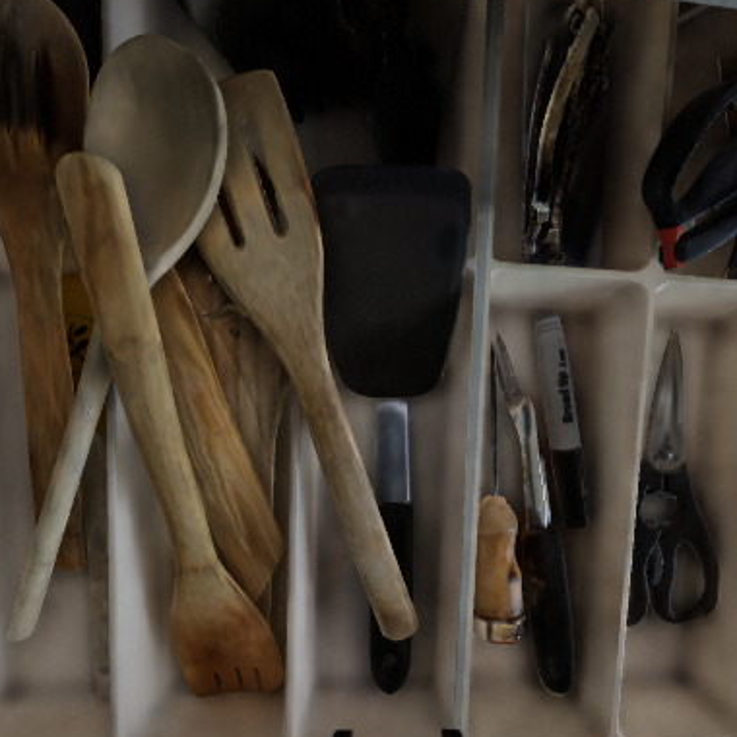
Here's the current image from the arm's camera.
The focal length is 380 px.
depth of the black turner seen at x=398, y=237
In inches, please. About 8.0 inches.
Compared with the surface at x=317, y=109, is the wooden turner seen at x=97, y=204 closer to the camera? Yes.
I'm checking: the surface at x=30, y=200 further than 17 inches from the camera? No.
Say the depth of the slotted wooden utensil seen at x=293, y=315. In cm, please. About 19.3 centimeters.
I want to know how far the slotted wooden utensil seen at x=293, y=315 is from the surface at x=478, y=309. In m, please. About 0.095 meters.
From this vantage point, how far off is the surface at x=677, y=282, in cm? About 21.0 centimeters.
